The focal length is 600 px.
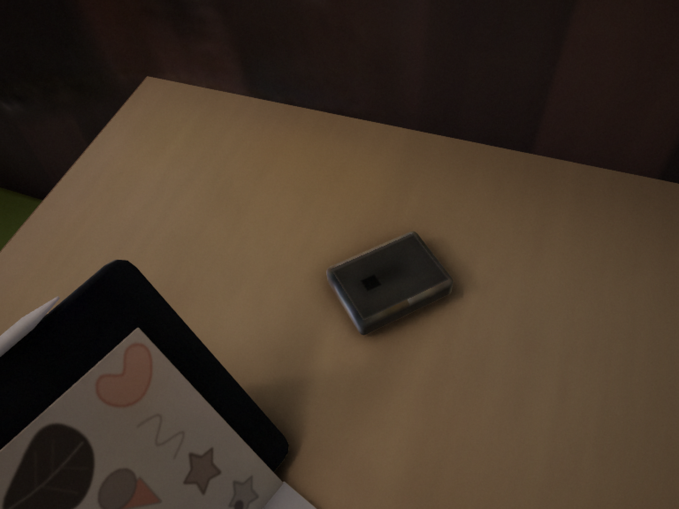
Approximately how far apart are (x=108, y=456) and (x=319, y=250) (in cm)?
24.9

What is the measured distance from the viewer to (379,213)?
21.77 inches

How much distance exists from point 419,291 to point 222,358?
163mm

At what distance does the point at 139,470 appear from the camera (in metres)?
0.35

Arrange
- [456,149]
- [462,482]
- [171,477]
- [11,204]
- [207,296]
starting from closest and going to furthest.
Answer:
[171,477] → [462,482] → [207,296] → [456,149] → [11,204]

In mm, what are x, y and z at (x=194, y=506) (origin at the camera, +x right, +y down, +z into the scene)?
(-90, 156, 374)

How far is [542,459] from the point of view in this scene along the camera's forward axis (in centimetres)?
41.6

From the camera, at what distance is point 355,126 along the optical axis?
623 millimetres

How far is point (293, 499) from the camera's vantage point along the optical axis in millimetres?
403

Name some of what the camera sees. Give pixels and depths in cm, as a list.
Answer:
- small dark grey box (370, 292): 47.9 cm
- white stylus (13, 334): 31.5 cm
- black rectangular slab (46, 360): 32.8 cm

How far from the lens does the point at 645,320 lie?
0.48 metres

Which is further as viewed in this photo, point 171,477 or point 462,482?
point 462,482

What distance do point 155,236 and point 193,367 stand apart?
206 millimetres

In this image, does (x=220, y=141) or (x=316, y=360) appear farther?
(x=220, y=141)

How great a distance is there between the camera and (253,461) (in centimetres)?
39.7

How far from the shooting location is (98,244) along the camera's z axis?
1.788ft

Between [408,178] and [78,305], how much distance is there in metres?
0.34

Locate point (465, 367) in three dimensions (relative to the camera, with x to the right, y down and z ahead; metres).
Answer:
(0.096, 0.086, 0.459)
